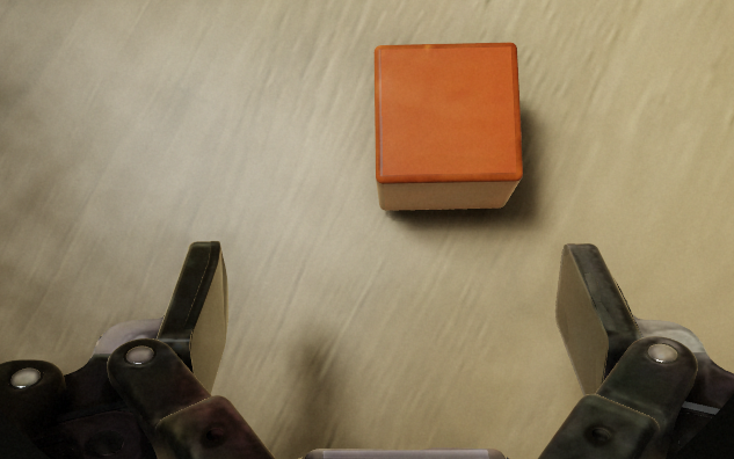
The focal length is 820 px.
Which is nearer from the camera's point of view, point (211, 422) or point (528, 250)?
point (211, 422)

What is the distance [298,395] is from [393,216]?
0.062 meters

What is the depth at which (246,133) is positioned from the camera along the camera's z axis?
0.865 feet

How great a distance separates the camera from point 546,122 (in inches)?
10.27

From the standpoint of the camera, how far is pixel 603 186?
0.257 meters

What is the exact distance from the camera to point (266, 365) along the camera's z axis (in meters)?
0.251

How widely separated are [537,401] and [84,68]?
0.179 meters

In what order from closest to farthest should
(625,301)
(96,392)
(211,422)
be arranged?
(211,422) → (96,392) → (625,301)

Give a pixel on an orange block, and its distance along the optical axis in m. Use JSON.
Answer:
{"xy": [445, 113], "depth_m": 0.221}

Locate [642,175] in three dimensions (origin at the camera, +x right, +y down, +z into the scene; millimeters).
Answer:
(86, -17, 257)

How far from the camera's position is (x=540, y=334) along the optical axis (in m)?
0.250

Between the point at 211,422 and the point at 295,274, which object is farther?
the point at 295,274

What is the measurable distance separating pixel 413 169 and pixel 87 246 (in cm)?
11.0

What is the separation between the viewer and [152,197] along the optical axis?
26.1cm

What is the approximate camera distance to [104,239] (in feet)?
0.851

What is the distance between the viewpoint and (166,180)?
262 mm

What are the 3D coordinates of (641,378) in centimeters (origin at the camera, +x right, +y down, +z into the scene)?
(4.6, 2.5, 13.9)
